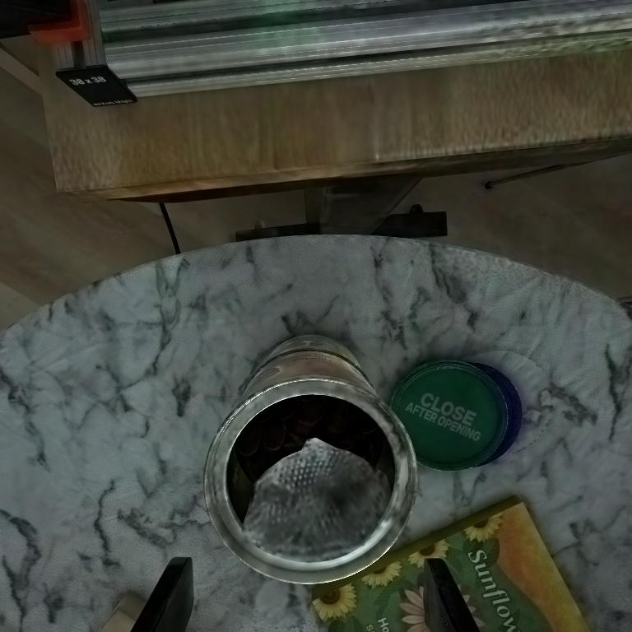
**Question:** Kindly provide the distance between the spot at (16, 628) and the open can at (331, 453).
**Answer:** 0.363 metres

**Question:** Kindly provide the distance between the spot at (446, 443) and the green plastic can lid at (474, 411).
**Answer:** 0.033 metres

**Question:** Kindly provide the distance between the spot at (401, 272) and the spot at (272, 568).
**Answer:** 0.196 metres

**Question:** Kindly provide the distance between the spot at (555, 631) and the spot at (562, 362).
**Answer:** 0.212 metres

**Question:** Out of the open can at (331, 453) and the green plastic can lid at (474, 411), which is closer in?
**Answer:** the open can

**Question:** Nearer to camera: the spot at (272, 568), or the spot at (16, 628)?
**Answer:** the spot at (272, 568)

